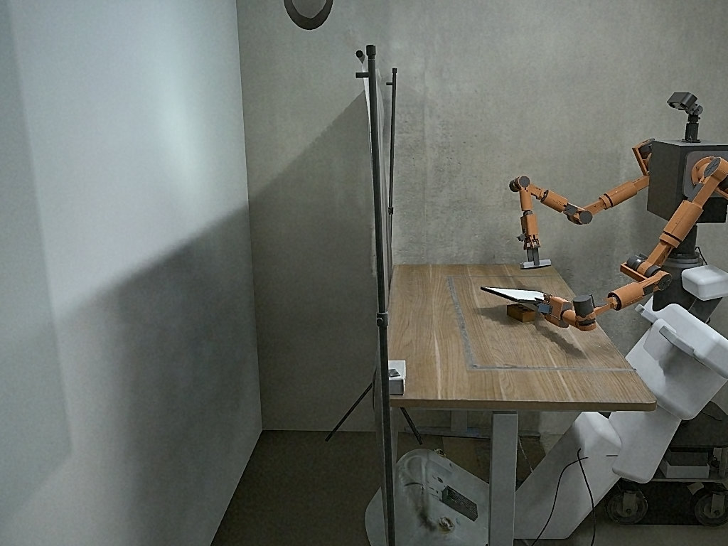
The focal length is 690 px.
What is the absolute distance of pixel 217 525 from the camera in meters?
2.71

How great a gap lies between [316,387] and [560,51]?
1942mm

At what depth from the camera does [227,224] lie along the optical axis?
113.37 inches

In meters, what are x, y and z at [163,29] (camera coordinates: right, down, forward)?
(-0.628, -0.761, 2.142)

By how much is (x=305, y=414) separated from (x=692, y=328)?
6.221 ft

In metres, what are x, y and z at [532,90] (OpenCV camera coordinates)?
(0.741, -0.804, 3.020)

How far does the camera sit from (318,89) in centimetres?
308.8

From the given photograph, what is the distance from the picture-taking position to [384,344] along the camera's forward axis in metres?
1.61

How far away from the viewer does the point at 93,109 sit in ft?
5.50

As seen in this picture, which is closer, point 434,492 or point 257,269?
point 434,492

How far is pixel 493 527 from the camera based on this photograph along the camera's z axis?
6.309ft

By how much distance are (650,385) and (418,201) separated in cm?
130.5

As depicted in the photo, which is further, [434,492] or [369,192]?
[369,192]

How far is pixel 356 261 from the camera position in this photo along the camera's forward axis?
326.7 cm

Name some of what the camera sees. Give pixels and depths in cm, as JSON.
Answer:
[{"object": "small whiteboard", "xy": [515, 296], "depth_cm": 239.2}]

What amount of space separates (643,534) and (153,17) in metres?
2.53

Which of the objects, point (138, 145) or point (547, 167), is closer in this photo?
point (138, 145)

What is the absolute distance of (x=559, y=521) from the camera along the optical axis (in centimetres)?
259.6
